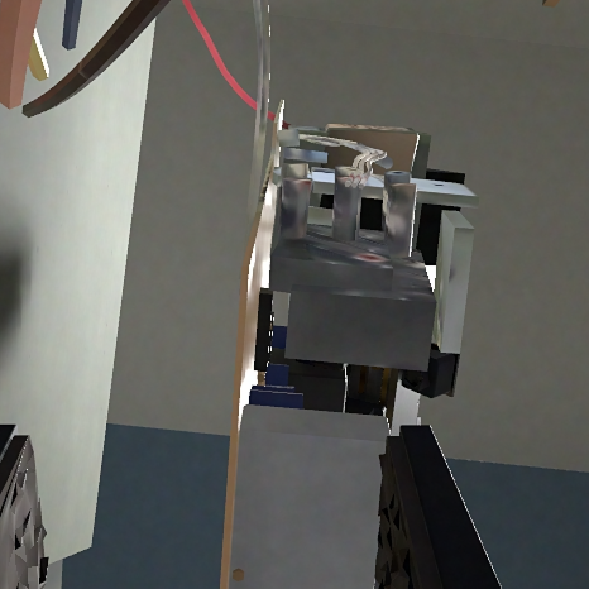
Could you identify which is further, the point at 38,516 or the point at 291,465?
the point at 291,465

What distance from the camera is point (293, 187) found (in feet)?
0.880

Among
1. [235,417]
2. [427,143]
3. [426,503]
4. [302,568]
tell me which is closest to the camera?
[426,503]

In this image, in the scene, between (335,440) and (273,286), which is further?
(273,286)

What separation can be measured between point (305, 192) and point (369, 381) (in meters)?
0.277

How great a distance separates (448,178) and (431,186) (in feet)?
0.252

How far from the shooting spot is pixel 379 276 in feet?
0.814

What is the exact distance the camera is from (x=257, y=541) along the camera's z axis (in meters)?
0.219

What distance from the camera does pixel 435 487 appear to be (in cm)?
10.8

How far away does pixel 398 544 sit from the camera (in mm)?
105

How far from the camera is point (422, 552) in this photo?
98mm

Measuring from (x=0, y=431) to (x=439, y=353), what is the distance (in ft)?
1.345

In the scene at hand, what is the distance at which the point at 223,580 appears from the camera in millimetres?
213

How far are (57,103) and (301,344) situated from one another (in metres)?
0.178

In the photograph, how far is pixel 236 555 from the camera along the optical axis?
0.722ft

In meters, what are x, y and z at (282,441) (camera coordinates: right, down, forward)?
(-0.003, 0.035, 0.211)

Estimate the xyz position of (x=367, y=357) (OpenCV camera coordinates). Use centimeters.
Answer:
(2.0, 1.7, 24.7)
